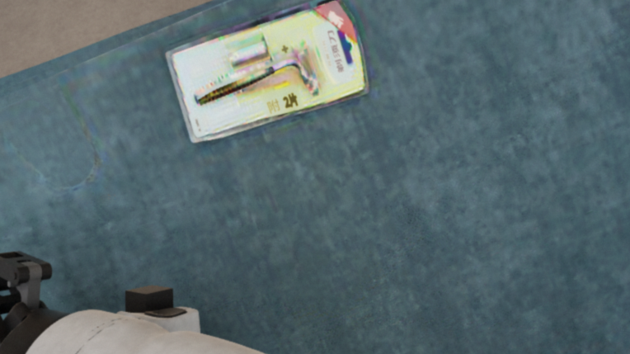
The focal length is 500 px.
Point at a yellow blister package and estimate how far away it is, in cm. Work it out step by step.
Position in the image: (264, 61)
Opposite edges: (177, 97), (360, 40)
Span in pixels = sqrt((360 - 177)**2 + (97 - 40)**2) = 192 px
Physical span ~ 19.8 cm
Depth = focal length * physical span / span in pixels = 500 * 19.8 / 192 = 51.6 cm
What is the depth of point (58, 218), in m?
0.516
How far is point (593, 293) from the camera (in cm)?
50.1
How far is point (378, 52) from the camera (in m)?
0.526
